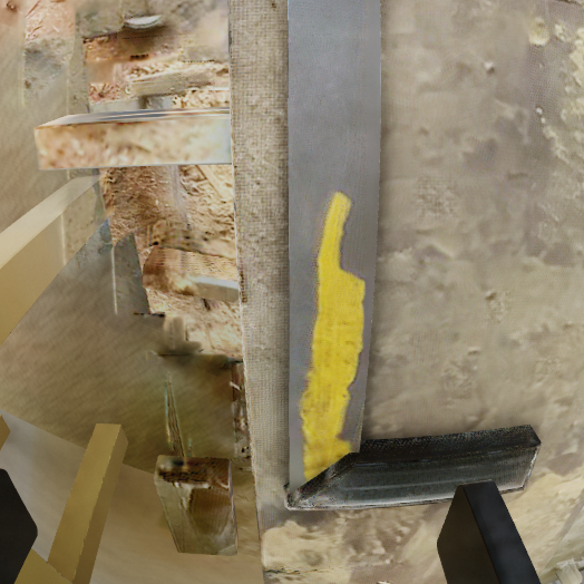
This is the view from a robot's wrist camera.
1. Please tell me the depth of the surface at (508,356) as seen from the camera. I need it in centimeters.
20.8 centimeters
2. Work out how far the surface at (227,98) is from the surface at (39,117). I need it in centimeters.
34.4 centimeters
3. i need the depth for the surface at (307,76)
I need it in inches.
6.0 inches
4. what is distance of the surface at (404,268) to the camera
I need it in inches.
7.4 inches
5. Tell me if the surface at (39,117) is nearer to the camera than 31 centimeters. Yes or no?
no
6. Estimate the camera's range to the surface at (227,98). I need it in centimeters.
65.1 centimeters
